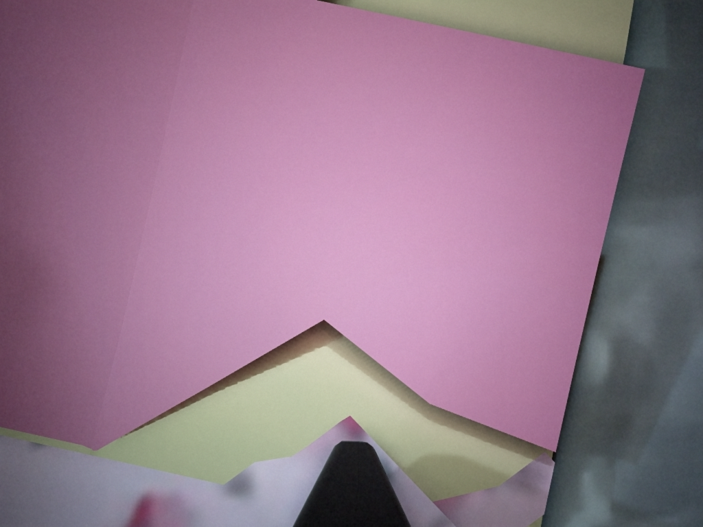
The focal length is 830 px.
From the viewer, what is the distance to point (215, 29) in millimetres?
115

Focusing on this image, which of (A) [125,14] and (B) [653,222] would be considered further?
(B) [653,222]

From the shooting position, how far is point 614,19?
12.7cm

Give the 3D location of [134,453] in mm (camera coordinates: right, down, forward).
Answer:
(-30, 27, 117)

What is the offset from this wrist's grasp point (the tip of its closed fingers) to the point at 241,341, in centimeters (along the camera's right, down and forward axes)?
(-1.6, -1.8, 0.6)

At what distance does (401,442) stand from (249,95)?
0.053 metres

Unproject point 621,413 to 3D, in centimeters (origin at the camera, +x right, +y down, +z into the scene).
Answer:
(4.2, 2.3, 13.0)

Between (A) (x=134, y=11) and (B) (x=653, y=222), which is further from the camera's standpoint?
(B) (x=653, y=222)

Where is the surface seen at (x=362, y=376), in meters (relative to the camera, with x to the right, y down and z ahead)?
(0.002, 0.016, 0.119)

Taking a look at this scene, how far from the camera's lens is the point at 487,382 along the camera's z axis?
0.115 m

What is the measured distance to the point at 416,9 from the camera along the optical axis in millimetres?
126

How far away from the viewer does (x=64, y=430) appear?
0.117m

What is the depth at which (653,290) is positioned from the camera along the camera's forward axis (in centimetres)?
13.4

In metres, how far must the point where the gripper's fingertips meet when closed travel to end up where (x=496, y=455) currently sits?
0.021

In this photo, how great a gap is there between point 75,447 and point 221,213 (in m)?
0.039

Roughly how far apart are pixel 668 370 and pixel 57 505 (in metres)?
0.094

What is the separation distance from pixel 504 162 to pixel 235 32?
0.041m

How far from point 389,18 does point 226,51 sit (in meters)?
0.023

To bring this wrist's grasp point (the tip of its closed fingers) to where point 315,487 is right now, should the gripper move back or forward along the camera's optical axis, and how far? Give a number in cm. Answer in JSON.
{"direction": "back", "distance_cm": 1.8}

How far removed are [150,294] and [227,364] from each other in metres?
0.015

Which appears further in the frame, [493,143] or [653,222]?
[653,222]

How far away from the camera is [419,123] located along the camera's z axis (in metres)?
0.114

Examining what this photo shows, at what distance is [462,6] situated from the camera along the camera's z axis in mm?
126

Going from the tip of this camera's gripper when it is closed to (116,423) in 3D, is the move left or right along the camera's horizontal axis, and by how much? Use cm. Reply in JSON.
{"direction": "left", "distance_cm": 3.3}

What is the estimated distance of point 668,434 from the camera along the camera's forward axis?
129mm
